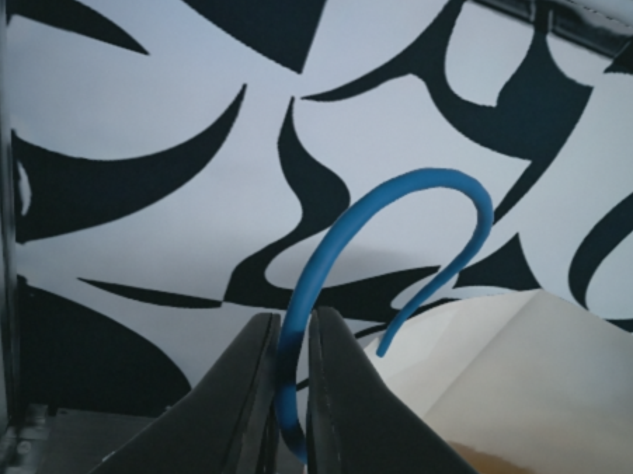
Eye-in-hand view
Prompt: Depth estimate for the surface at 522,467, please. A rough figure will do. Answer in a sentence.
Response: I'd estimate 35cm.

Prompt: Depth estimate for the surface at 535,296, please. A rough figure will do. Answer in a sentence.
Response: I'd estimate 23cm.

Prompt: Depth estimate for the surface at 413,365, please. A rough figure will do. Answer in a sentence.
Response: I'd estimate 24cm.

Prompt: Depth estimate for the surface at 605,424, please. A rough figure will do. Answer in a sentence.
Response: I'd estimate 27cm.

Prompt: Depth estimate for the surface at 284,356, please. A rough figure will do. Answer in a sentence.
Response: I'd estimate 7cm.

